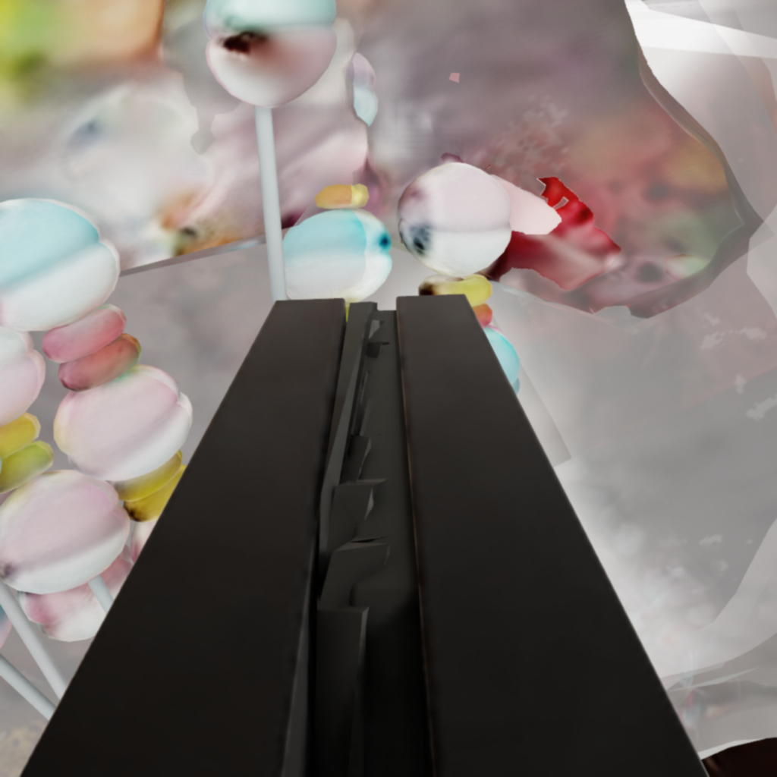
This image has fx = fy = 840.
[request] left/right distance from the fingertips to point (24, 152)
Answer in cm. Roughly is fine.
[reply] Best guess: 8 cm left.
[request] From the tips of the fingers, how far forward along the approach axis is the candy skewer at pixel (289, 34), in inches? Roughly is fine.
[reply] 4 in forward.
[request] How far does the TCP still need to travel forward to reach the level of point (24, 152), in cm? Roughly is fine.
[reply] Approx. 11 cm.
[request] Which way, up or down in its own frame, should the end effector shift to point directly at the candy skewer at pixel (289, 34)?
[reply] You'd move up.
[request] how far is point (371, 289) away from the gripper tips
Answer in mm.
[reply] Estimated at 127 mm.
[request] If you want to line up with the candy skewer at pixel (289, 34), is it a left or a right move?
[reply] The answer is left.
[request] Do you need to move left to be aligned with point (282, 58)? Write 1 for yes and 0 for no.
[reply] 1
